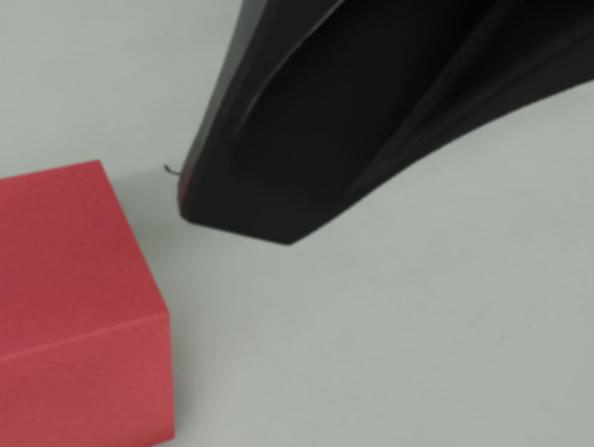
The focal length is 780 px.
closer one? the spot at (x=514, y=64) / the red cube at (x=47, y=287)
The spot at (x=514, y=64).

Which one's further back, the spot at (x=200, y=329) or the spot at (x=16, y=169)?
The spot at (x=16, y=169).

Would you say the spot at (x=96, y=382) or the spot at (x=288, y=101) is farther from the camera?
The spot at (x=96, y=382).

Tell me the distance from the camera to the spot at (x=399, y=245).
24.8 centimeters.

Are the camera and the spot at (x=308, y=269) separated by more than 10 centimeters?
Yep.

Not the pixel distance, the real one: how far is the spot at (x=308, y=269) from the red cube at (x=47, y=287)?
9.5 centimeters.

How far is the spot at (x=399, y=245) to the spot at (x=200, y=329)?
7.1 centimeters.

